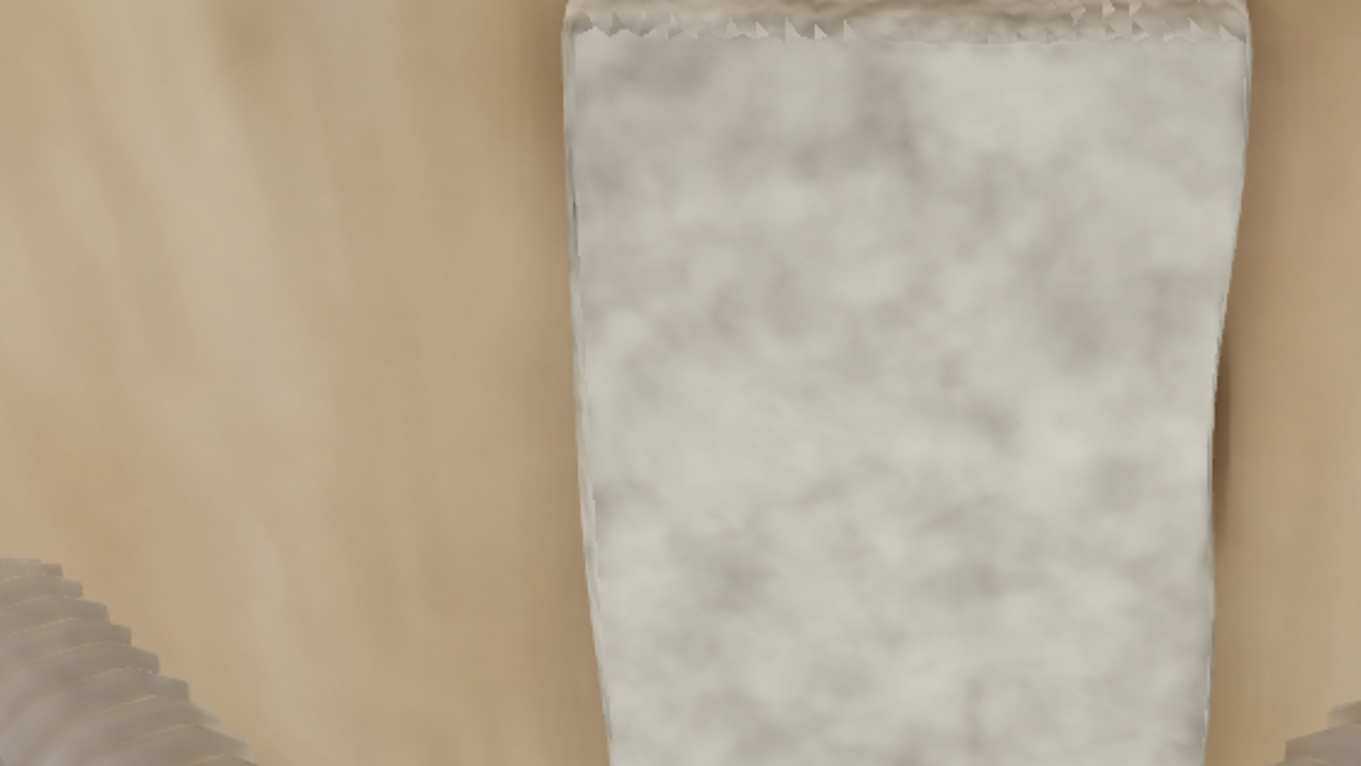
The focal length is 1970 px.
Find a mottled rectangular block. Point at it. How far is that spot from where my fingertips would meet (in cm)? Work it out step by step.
Where the fingertips would meet: at (810, 637), depth ≈ 17.6 cm
Mottled rectangular block: at (1008, 250), depth ≈ 19.1 cm
Forward = object depth - fingertip depth = 19.1 - 17.6 = 1.5 cm
Right of the fingertips ≈ 1.9 cm
Down from the fingertips ≈ -3.5 cm
Straight-line distance = √(forward² + right² + down²) = √(1.5² + 1.9² + (-3.5)²) = 4.3 cm
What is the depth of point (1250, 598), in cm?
23.8
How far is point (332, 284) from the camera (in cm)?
22.3
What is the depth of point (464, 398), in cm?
22.9
